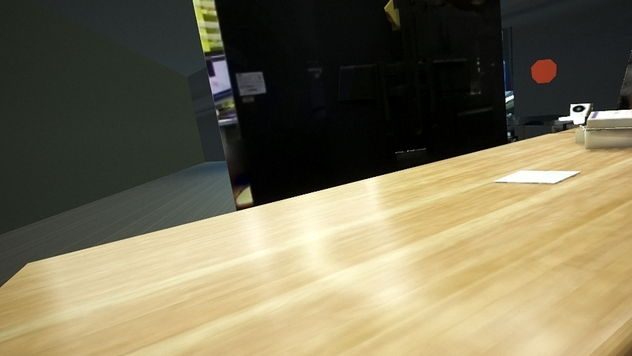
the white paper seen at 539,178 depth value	55.2 centimetres.
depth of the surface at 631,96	154.1 centimetres.
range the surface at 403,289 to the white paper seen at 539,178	43.7 centimetres.
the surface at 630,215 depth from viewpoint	34.9 centimetres.
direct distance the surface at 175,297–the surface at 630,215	51.0 centimetres.
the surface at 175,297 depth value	32.8 centimetres.
